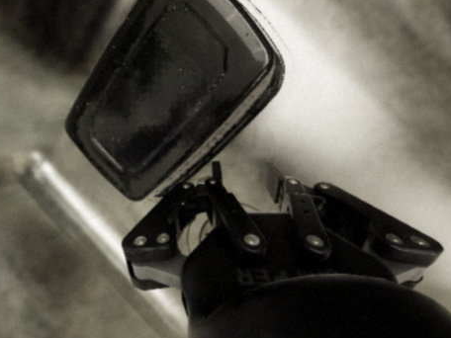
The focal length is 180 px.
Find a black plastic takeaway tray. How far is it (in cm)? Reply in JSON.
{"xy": [135, 77], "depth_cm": 14.5}
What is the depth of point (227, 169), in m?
0.195
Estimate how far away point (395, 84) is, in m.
0.144
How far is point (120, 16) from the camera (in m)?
0.178
